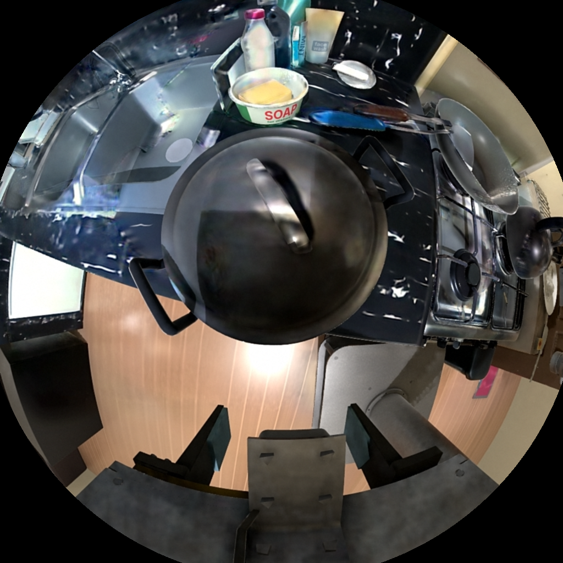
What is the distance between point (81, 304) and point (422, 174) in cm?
198.7

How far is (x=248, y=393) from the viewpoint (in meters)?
1.054

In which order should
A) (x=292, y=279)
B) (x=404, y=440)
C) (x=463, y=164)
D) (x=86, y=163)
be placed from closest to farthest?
(x=292, y=279)
(x=463, y=164)
(x=86, y=163)
(x=404, y=440)

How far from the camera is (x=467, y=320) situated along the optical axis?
0.936 feet

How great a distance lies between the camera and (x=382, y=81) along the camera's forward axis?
0.262 meters

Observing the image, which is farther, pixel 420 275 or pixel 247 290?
pixel 420 275

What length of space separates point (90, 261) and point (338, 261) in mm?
407

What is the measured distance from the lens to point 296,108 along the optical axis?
0.239 meters

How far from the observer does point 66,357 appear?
0.825 metres

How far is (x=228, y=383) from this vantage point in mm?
1057

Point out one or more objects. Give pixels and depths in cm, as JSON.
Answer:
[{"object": "stove", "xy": [475, 216], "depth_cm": 28.4}, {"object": "dark cookware", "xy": [248, 198], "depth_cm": 10.8}, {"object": "sink", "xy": [155, 112], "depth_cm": 40.1}, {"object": "black cookware", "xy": [512, 255], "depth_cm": 26.3}, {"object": "spatula", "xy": [344, 119], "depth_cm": 24.4}, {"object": "kitchenware", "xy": [489, 191], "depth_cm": 27.6}]

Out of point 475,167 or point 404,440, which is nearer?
point 475,167

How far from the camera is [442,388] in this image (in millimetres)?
1037

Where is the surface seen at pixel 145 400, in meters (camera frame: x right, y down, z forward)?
(-0.960, 0.840, 1.058)

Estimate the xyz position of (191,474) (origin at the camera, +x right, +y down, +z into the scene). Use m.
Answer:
(-0.040, 0.086, 0.056)

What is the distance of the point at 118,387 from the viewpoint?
41.78 inches

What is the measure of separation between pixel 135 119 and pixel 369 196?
655 millimetres

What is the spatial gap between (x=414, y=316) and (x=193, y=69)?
71.1 cm
